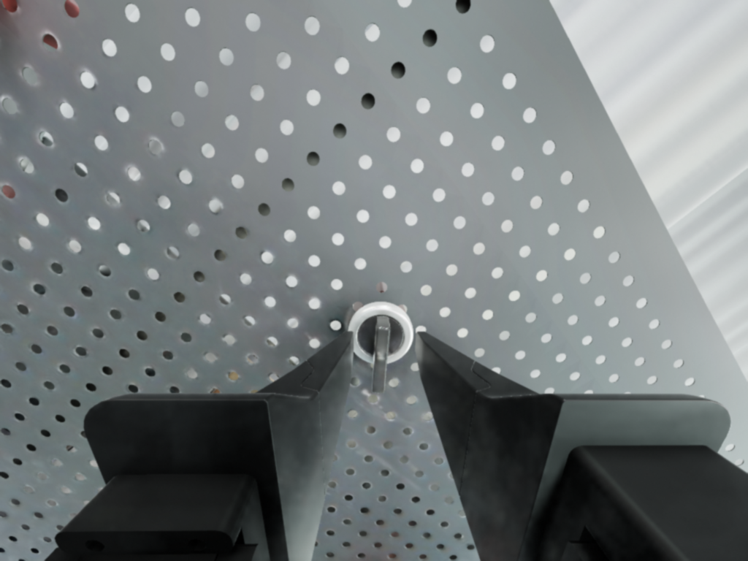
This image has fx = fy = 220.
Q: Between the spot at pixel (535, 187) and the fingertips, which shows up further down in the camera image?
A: The fingertips
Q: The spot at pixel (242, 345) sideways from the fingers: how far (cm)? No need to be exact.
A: Left 8 centimeters
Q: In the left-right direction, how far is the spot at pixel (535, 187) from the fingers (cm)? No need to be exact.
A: Right 7 centimeters
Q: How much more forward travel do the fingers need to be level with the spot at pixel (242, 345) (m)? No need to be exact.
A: 0.01 meters
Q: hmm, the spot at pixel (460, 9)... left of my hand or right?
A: Right
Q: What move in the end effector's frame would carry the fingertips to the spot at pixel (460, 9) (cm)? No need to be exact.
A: Right 3 centimeters, up 14 centimeters, forward 1 centimeter
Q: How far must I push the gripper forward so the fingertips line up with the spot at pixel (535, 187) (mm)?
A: 10 millimeters
